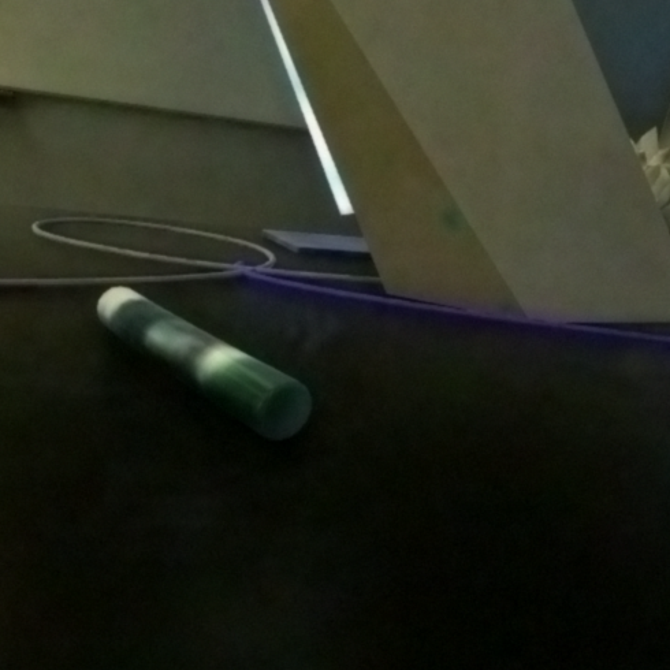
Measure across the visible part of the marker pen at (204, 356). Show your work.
Physical size: about 1.7 cm
Opposite edges: (187, 384), (217, 338)
Size in pixels = sqrt((217 - 187)^2 + (384 - 338)^2) = 55 px
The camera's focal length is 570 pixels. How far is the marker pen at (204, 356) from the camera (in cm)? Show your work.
Distance from the camera = focal length * physical size / size in pixels = 570 * 1.7 / 55 = 17.6 cm
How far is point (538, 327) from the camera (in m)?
0.327
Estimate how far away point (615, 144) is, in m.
0.334
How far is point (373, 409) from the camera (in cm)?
18.7
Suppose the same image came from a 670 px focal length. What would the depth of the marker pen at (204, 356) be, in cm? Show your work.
Distance from the camera = focal length * physical size / size in pixels = 670 * 1.7 / 55 = 20.7 cm
